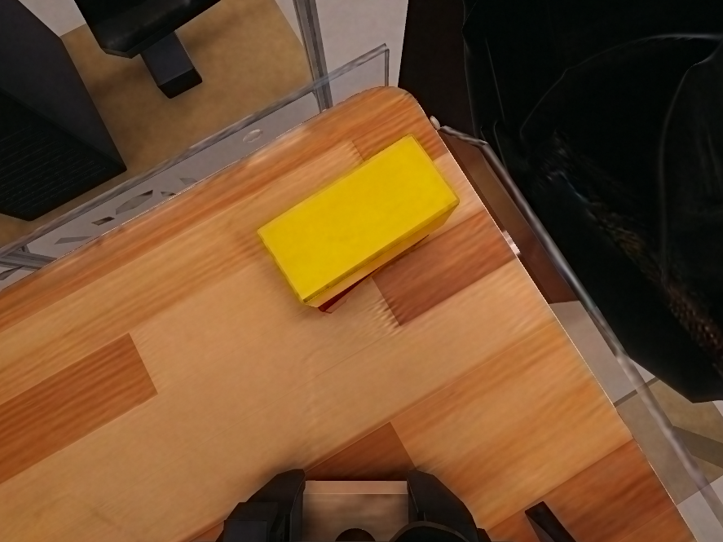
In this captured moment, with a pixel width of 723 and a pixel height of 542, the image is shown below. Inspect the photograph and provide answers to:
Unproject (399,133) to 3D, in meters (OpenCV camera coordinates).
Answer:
(0.019, -0.068, 0.188)

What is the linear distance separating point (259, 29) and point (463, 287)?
60.6cm

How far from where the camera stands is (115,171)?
55.9cm

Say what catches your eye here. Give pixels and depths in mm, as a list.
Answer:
- yellow bar [318,231]: 122 mm

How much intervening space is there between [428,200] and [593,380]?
0.12 metres

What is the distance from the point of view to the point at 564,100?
0.910ft

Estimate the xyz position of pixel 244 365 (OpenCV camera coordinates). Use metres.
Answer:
(-0.053, 0.043, 0.176)

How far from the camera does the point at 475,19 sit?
0.29m

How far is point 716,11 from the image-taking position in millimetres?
199

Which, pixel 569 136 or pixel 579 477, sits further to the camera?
pixel 569 136

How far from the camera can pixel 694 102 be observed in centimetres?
19.5

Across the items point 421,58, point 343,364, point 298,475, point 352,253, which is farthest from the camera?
point 421,58

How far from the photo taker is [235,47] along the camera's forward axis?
0.60m

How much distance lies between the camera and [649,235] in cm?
29.4

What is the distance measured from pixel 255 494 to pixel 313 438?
1.53 inches

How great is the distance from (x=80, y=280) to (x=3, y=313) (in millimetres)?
37

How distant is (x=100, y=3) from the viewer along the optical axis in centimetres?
19.4

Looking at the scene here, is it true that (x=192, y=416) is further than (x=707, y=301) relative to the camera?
No
